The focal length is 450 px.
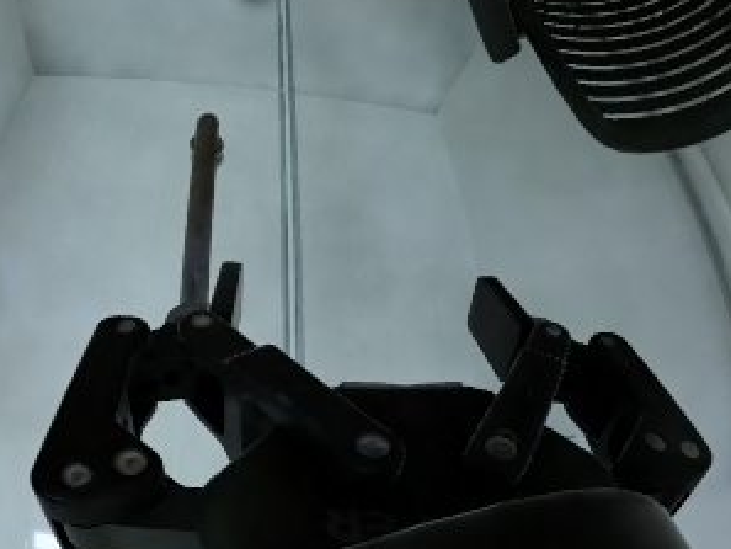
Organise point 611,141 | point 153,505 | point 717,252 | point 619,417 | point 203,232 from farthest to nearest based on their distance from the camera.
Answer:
point 717,252 → point 611,141 → point 203,232 → point 619,417 → point 153,505

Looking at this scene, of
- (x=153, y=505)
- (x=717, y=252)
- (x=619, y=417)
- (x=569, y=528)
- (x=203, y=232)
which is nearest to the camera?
(x=569, y=528)

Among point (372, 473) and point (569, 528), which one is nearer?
point (569, 528)

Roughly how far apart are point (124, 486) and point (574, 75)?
25.75 inches

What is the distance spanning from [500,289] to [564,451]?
7.7 cm

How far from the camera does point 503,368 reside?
0.144 metres

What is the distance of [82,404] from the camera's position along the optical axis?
0.239 feet

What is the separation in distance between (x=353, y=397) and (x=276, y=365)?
0.060ft

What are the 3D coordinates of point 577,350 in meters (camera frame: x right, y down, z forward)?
(0.065, 0.024, 0.129)

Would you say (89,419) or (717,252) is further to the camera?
(717,252)

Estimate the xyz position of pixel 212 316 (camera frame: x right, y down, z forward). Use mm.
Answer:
(-39, 11, 111)

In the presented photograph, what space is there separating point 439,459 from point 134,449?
0.182ft

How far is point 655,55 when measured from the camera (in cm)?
54.4

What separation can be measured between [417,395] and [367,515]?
0.116ft

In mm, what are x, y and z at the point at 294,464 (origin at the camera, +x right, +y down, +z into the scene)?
(-11, 34, 77)

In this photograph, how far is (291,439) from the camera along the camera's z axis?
0.082 metres

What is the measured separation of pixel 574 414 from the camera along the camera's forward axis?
0.130 m

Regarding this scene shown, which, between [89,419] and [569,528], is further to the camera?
[89,419]

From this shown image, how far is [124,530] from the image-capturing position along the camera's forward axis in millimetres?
61

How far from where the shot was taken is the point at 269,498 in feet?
0.226

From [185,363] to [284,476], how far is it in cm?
4.6

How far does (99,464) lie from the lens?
62 mm

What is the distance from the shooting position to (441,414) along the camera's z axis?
0.095 metres
